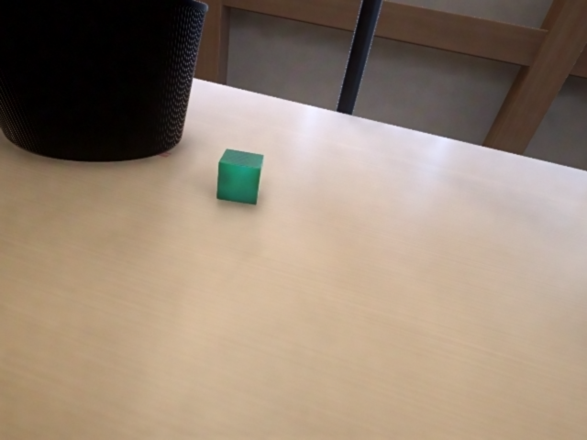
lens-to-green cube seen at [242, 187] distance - 154 millimeters.
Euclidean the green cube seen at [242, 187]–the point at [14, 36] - 109 millimeters.
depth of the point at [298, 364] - 87 millimeters.
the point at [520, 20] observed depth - 797 millimeters.
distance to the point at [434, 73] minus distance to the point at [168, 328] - 805 millimeters.
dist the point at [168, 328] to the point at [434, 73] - 1021 millimeters.
